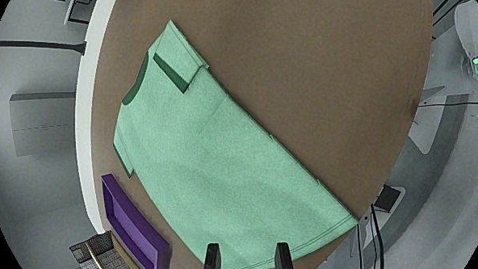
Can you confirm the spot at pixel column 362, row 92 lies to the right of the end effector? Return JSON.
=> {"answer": true}
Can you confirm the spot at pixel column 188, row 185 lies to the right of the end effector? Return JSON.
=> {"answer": false}
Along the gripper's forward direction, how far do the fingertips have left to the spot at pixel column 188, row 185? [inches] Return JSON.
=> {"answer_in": 7}
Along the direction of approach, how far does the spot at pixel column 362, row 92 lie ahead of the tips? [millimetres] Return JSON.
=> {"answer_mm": 90}
